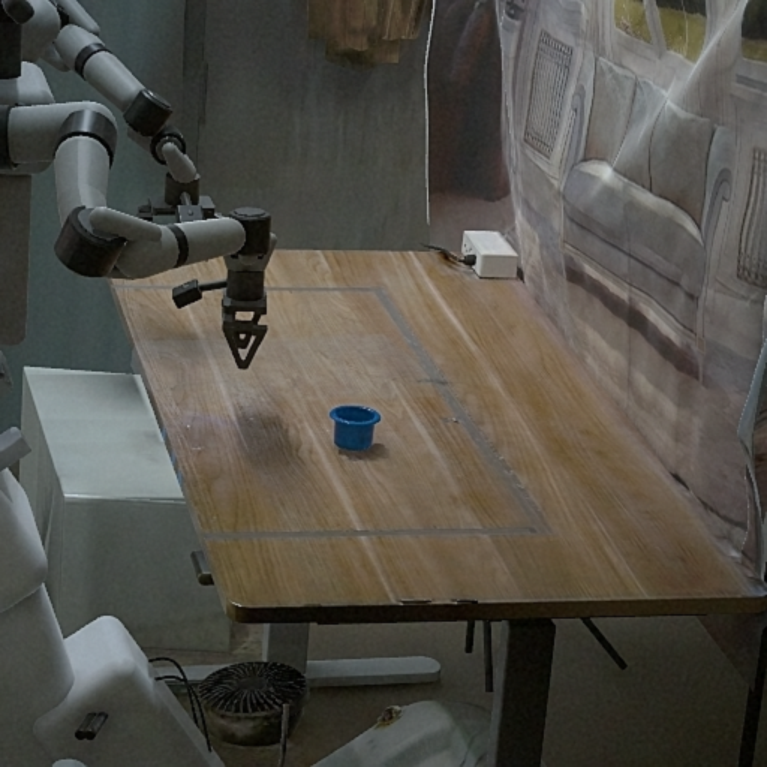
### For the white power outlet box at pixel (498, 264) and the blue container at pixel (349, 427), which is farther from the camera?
The white power outlet box.

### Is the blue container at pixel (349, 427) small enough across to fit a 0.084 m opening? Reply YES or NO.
YES.

